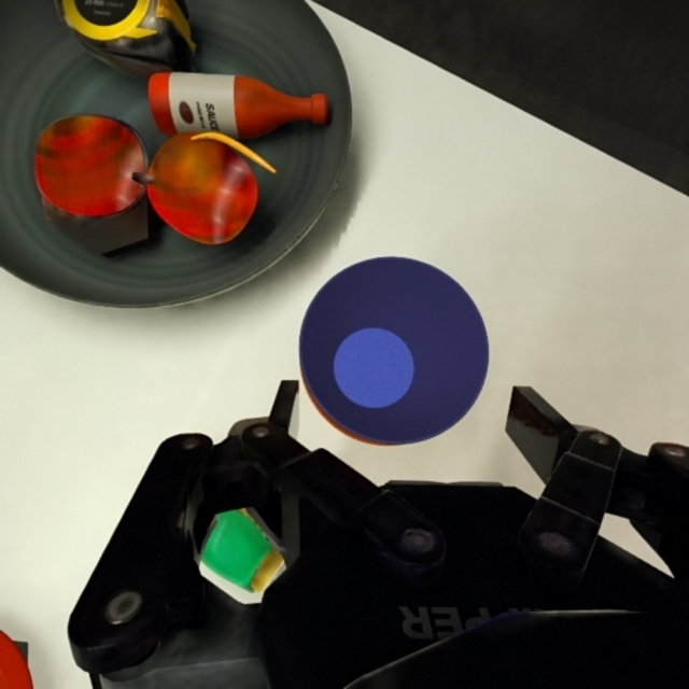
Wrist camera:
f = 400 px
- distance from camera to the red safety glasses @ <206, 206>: 235 mm
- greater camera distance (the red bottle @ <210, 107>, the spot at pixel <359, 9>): The spot at pixel <359, 9>
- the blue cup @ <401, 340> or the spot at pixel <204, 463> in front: The spot at pixel <204, 463>
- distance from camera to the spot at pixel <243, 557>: 197 mm
